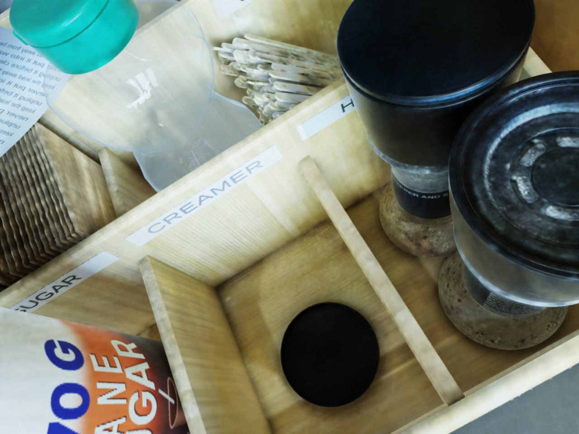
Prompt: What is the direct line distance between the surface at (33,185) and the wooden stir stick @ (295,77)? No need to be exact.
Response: 0.14 m

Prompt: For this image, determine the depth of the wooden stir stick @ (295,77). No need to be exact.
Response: 0.21 m

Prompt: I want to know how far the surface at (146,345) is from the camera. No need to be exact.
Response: 0.19 m

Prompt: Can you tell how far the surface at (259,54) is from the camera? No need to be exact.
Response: 0.21 m

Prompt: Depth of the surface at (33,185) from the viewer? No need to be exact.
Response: 0.20 m

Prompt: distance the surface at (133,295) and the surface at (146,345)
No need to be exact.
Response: 0.06 m

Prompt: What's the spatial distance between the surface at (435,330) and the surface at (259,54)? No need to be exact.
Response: 0.18 m

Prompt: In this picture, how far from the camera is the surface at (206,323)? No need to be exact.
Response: 0.24 m

